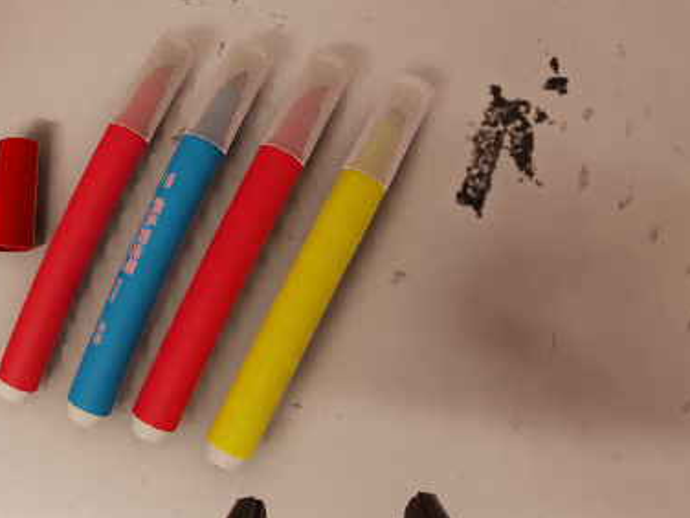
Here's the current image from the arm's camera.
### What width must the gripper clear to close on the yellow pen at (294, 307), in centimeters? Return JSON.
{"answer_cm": 1.4}

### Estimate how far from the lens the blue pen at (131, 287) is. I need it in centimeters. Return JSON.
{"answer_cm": 16.3}

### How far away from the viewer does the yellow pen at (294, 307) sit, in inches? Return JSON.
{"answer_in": 6.4}

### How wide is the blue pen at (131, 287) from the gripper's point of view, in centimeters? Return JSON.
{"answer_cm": 1.4}

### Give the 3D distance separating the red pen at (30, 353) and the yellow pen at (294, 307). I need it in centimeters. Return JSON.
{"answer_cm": 8.8}

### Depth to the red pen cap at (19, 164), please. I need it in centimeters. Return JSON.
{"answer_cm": 16.6}

